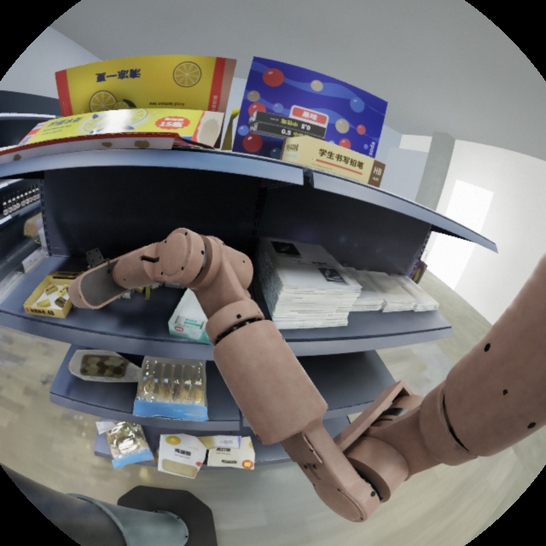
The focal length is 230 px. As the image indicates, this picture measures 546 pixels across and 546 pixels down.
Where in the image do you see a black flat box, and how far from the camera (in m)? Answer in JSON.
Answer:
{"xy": [314, 128], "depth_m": 0.411}

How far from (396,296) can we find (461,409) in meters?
0.643

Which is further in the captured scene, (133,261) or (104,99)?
(104,99)

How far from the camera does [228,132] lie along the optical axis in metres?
0.525

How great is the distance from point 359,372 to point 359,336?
484mm

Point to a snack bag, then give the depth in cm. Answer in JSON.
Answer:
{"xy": [91, 359], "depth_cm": 58.2}

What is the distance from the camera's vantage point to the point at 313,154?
1.118 feet

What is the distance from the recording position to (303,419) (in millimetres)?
141

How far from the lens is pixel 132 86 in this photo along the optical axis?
345mm

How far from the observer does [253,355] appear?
0.549 ft

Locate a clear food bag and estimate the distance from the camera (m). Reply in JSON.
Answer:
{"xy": [134, 445], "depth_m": 0.672}

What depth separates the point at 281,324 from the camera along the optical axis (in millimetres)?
475

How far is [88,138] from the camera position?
19.6 cm

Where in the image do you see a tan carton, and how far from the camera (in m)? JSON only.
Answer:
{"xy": [293, 146], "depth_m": 0.382}

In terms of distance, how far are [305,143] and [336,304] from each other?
331 mm

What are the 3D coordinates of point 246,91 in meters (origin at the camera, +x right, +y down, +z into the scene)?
(-0.064, -0.430, 0.425)

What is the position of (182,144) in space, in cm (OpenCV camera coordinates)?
(-14.1, -20.1, 30.3)

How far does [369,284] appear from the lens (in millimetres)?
670

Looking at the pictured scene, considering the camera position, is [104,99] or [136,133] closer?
[136,133]

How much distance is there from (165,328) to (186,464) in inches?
30.30

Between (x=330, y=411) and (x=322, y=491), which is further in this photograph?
(x=330, y=411)
